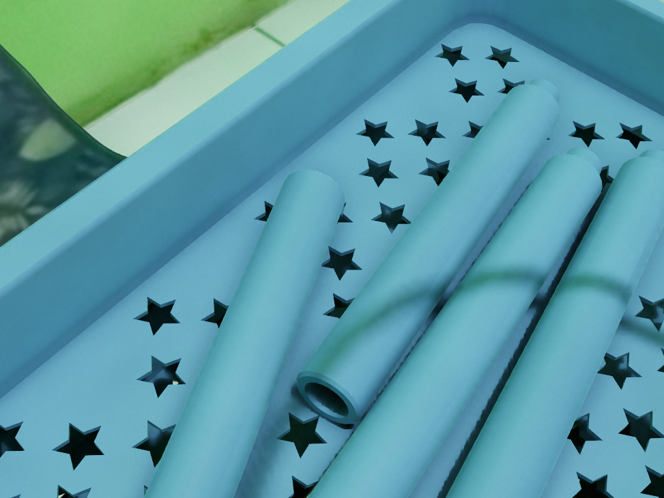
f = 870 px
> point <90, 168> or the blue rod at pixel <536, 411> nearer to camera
The blue rod at pixel <536, 411>.
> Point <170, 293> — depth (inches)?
About 10 inches.
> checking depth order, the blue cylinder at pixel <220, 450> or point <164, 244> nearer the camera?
The blue cylinder at pixel <220, 450>.
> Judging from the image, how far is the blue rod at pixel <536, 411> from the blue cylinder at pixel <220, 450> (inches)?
About 3 inches.
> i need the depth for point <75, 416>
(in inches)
About 9 inches.
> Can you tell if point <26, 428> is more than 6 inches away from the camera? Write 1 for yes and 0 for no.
1
